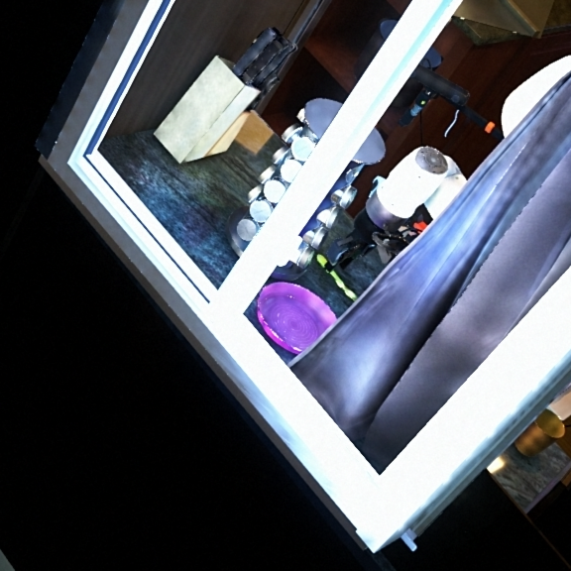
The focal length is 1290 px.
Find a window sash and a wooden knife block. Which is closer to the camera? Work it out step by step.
Window sash: at (399, 462), depth ≈ 212.1 cm
Wooden knife block: at (249, 83), depth ≈ 271.2 cm
Comparison: 212.1 < 271.2
Answer: window sash
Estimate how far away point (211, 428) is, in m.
2.487
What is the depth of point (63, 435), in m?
2.802
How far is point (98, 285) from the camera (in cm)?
261.2
